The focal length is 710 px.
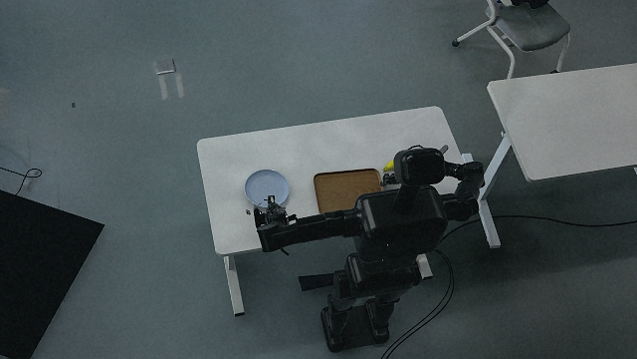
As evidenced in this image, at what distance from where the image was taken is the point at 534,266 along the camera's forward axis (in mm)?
3879

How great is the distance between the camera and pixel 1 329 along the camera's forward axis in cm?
342.0

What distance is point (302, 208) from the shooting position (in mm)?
3083

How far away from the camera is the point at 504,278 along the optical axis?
3.82 metres

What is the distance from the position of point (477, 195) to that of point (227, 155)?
1162 millimetres

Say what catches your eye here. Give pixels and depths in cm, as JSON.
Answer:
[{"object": "light blue plate", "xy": [261, 184], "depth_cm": 312.2}]

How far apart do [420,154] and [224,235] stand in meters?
1.05

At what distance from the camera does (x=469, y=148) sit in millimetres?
4274

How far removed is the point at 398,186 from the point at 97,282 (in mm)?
1627

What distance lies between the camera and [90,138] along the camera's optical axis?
407.0 cm

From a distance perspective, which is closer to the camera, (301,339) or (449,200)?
(449,200)

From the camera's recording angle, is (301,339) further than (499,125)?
No

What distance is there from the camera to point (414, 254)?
2611mm

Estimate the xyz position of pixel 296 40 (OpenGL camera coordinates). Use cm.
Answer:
(-14.7, 90.9, -461.8)

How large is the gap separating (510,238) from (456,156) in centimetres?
89.6

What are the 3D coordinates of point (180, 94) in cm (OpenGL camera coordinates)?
(-84.0, 51.9, -429.7)

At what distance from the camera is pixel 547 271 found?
3.87m

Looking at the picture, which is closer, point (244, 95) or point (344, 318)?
point (344, 318)
